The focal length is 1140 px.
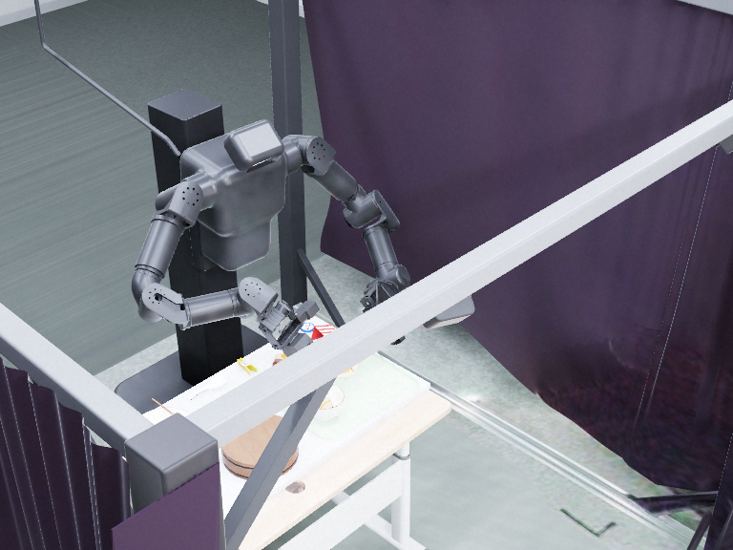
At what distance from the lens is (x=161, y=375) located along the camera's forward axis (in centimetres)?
387.1

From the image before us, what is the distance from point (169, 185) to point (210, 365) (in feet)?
2.08

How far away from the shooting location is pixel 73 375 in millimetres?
1559

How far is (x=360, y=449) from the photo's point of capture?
3128 mm

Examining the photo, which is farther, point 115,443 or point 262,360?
point 262,360

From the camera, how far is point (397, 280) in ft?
11.18

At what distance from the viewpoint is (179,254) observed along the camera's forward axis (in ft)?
11.56

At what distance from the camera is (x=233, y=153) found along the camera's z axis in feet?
10.11

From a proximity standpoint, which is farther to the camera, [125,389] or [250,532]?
[125,389]

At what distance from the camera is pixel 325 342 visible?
5.341 feet

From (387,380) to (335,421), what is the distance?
0.24 meters

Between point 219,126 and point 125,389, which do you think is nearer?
point 219,126

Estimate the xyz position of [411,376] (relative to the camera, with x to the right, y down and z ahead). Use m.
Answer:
(0.133, 0.298, 3.345)

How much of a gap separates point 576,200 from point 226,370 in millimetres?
1672

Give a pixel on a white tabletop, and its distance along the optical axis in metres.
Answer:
[324, 448], 3.102 metres

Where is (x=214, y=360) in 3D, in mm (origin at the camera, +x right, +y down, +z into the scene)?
(-495, 278, 3683)

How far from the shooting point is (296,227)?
452.4cm

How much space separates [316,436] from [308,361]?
1.59 m
